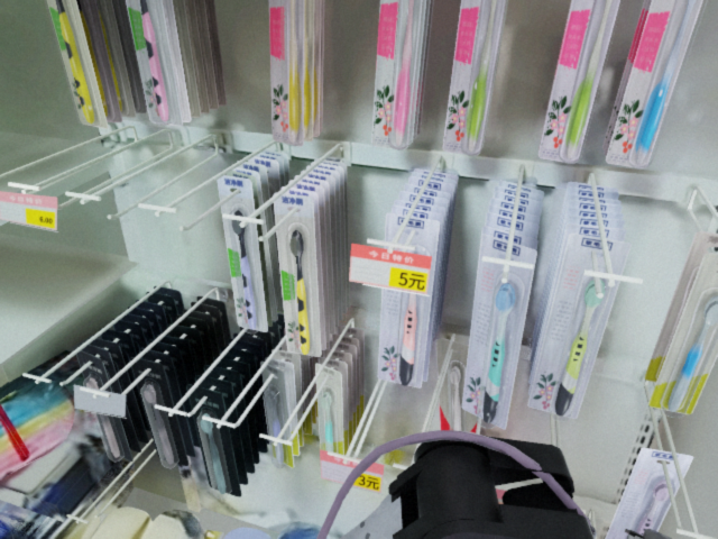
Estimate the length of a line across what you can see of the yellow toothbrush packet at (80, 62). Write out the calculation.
Physical size ≈ 3.1 cm
Edges: (62, 67), (91, 60)
Size in pixels = √((91 − 62)² + (67 − 60)²) = 30 px
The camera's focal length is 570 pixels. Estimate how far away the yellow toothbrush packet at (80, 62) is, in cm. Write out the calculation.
Depth = focal length × physical size / size in pixels = 570 × 3.1 / 30 = 58.9 cm
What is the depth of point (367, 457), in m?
0.48
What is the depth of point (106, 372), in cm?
80.1
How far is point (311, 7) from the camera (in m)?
0.61
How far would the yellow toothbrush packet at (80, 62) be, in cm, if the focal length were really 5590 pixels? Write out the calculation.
Depth = focal length × physical size / size in pixels = 5590 × 3.1 / 30 = 577.6 cm
